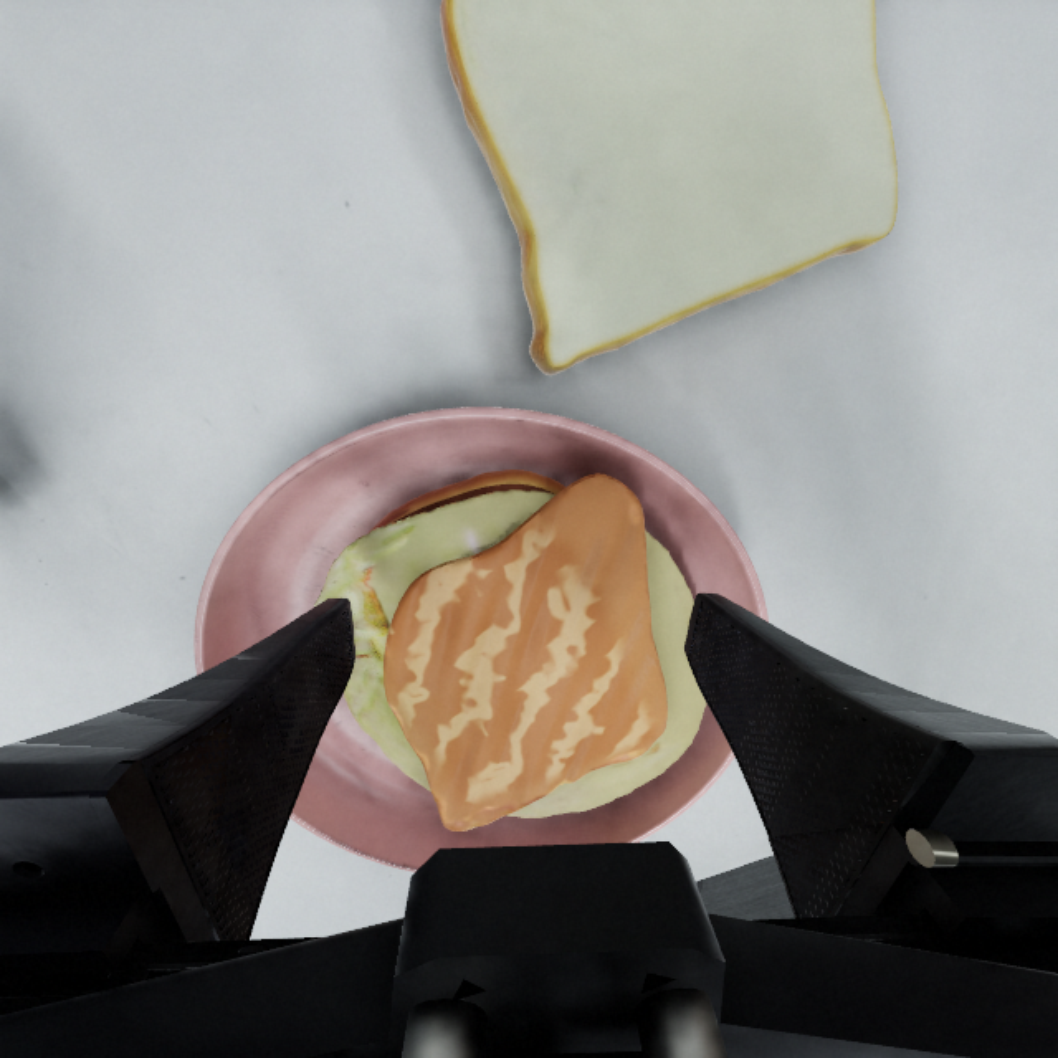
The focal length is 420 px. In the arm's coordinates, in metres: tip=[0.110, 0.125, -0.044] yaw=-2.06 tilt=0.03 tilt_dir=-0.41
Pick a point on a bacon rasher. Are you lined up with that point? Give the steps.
Bacon rasher: at (518, 633)
Spot straight below the gripper: (520, 585)
Error right in the picture ≈ 0.000 m
Error up in the picture ≈ -0.021 m
Picture right, in the arm's axes = (cos(yaw), sin(yaw)) = (cos(-2.06), sin(-2.06)) = (-0.470, -0.883)
Picture up, in the arm's axes = (-sin(yaw), cos(yaw)) = (0.883, -0.470)
Move = error right · picture right + error up · picture up = 0.000 · (-0.470, -0.883) + (-0.021) · (0.883, -0.470) = (-0.019, 0.010) m
Goal = tip + move = (0.110, 0.125) + (-0.019, 0.010) = (0.091, 0.135) m
Length of the move = √((-0.019)² + 0.010²) = 0.021 m
Lined up (within 0.02 m)? 0.021 ≥ 0.02, so no
